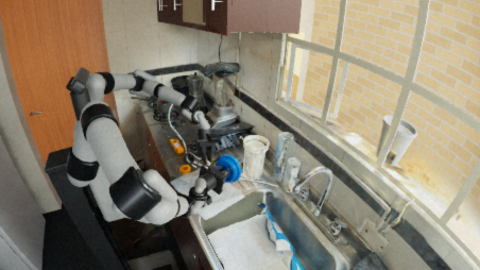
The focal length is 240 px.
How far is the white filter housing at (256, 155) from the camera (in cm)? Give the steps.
Real size ≈ 20.2 cm
Opposite edges: (256, 135), (256, 179)
Apparent size = 179 − 135 = 44 px
Distance from the camera = focal length × real size / apparent size = 240 × 20.2 / 44 = 110.2 cm
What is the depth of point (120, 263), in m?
1.069
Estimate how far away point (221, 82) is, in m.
1.185
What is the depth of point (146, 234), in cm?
191.7
